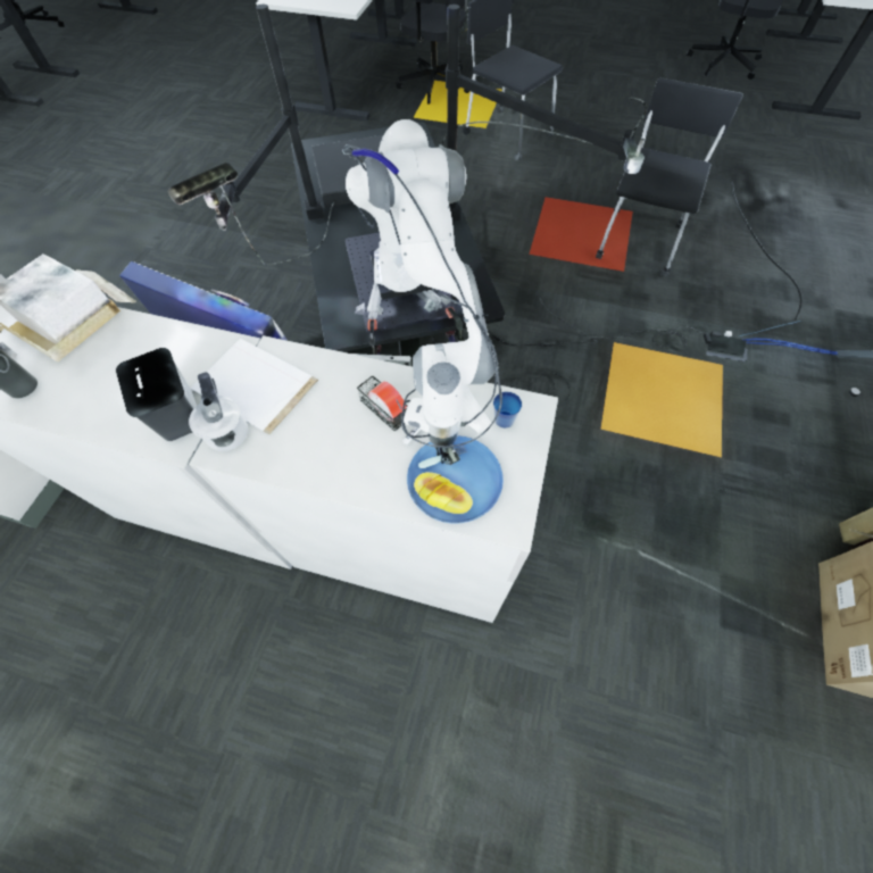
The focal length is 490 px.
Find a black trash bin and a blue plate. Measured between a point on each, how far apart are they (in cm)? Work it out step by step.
Black trash bin: at (163, 418), depth ≈ 126.0 cm
Blue plate: at (489, 480), depth ≈ 127.1 cm
Gap across the image ≈ 85.3 cm
Depth gap = 127.1 - 126.0 = 1.1 cm
Straight-line distance = sqrt(gap across the image^2 + depth gap^2) = sqrt(85.3^2 + 1.1^2) = 85.3 cm
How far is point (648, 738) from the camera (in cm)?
188.4
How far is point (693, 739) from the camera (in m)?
1.880
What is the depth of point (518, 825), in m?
1.760
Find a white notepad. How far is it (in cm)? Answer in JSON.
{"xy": [250, 380], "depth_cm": 143.7}
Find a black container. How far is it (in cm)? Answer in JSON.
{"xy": [149, 375], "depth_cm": 125.6}
